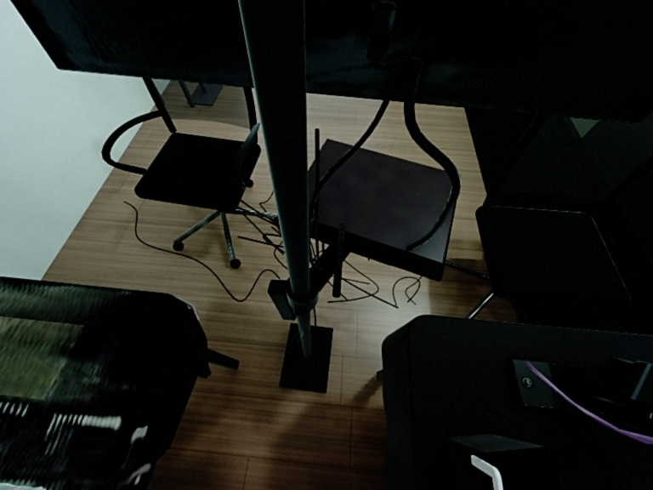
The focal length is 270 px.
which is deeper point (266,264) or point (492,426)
Point (266,264) is the farther one.
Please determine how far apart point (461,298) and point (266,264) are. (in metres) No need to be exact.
~1.01 m
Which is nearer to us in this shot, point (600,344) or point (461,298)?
Point (600,344) sits closer.
